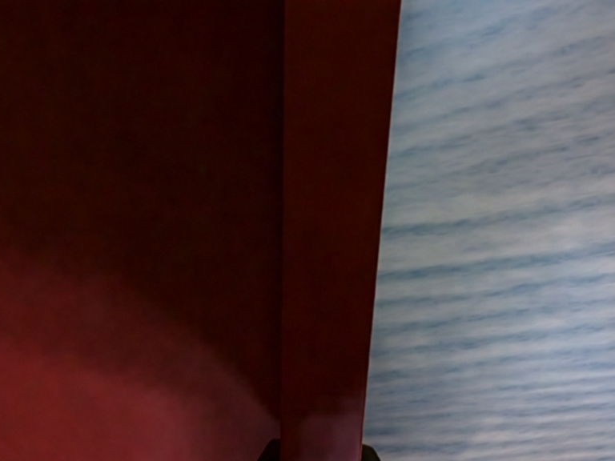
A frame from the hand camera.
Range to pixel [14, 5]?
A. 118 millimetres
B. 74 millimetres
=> B
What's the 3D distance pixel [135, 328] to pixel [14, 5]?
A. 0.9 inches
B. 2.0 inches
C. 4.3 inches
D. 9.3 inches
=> B
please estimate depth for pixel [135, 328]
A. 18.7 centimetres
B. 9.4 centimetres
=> B
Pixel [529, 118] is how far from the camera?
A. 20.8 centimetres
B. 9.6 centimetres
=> B
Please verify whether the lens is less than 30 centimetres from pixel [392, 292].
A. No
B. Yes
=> B
